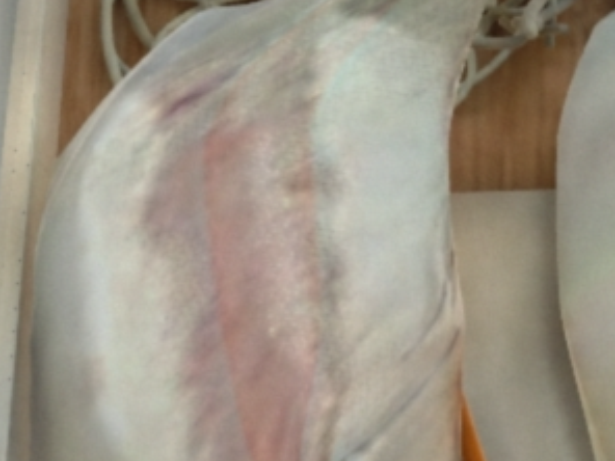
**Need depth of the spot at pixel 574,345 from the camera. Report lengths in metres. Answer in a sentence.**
The distance from the camera to the spot at pixel 574,345 comes out to 0.766 m.

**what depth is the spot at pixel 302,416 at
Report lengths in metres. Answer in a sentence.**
From the lens, the spot at pixel 302,416 is about 0.721 m away.

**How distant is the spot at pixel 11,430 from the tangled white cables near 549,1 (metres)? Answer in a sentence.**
The distance separating the tangled white cables near 549,1 and the spot at pixel 11,430 is roughly 0.245 m.

